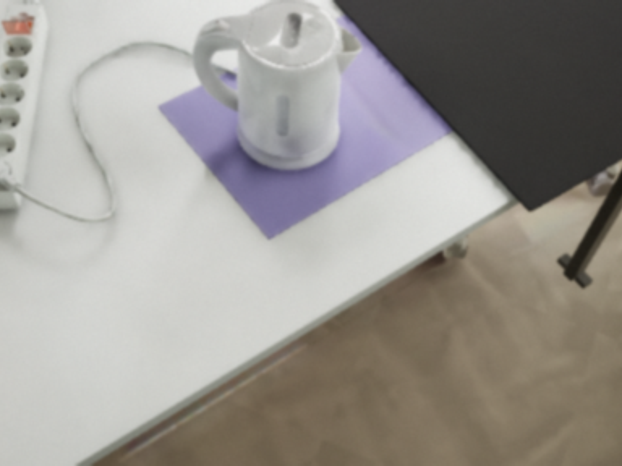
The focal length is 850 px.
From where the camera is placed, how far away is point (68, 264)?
40.33 inches

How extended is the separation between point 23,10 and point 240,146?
1.202 ft

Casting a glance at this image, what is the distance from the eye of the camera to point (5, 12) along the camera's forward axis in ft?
4.096

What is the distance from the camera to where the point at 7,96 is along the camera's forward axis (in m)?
1.131

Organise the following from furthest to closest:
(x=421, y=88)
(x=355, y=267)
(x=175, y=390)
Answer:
(x=421, y=88) > (x=355, y=267) > (x=175, y=390)

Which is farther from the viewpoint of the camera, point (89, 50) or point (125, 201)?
point (89, 50)

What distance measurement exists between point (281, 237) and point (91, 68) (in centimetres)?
38.1

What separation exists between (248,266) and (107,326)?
17.7 centimetres

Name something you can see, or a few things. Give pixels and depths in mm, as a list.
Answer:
- white extension cord (4,117): 1112 mm
- white electric kettle (284,46): 995 mm
- purple mat (370,141): 1142 mm

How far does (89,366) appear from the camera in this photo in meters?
0.955

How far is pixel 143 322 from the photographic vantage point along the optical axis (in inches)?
38.83

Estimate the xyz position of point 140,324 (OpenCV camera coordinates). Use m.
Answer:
(-0.196, 0.105, 0.985)

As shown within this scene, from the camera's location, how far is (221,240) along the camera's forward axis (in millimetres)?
1051

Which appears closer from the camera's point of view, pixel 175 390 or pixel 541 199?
pixel 175 390

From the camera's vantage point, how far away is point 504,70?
1213mm

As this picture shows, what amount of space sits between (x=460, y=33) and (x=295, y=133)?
0.355 meters

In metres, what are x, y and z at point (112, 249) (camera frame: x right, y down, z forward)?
(-0.239, 0.021, 1.038)

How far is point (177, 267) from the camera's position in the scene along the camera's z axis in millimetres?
1027
